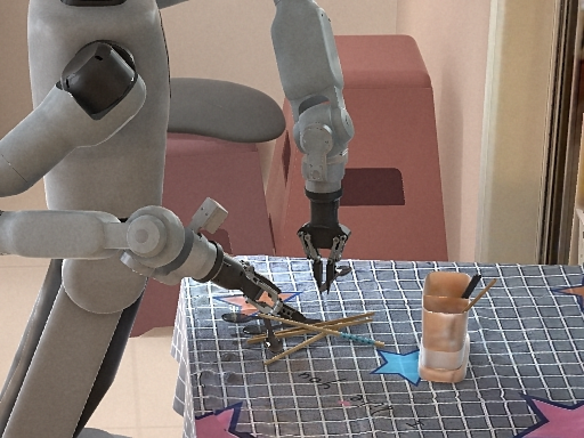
**How far does the blue patterned chopstick @ (355, 338) lie from the point of view of this shot? Roughly is fine.**
approx. 4.2 metres

**i need the depth for point (316, 66)
Roughly is fine.**
approx. 4.0 metres

**Give an estimate of the distance between the utensil holder @ (449, 359) and the dark spoon @ (272, 343). Roughly is fine.**
approx. 0.3 metres

**What's the straight distance from point (155, 51) over to the blue patterned chopstick @ (355, 338)? Roughly is fine.**
approx. 0.7 metres

**how about the utensil holder @ (449, 359), is it farther than 9.5 metres from the camera
Return a boolean.**
false

